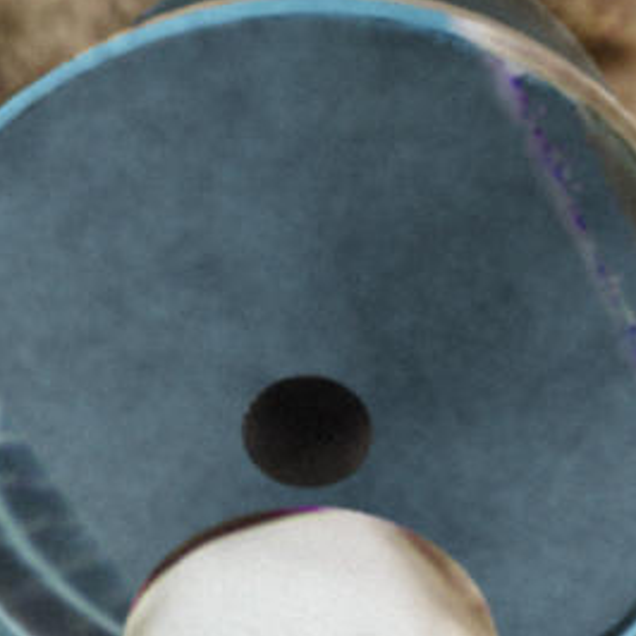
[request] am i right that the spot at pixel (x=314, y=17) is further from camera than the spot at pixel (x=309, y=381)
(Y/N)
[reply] N
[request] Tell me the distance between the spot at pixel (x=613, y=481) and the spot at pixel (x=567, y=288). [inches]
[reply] about 1.4in
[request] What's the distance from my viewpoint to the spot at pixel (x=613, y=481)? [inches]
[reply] about 6.9in
